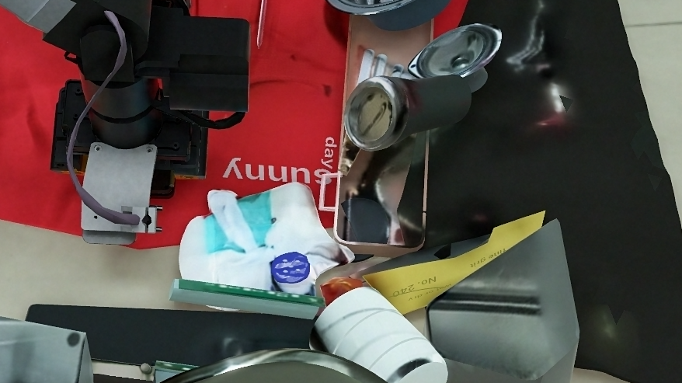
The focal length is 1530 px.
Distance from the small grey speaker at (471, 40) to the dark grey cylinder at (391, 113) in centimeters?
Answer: 14
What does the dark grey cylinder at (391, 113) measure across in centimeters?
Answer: 5
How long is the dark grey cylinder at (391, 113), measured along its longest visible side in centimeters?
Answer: 11
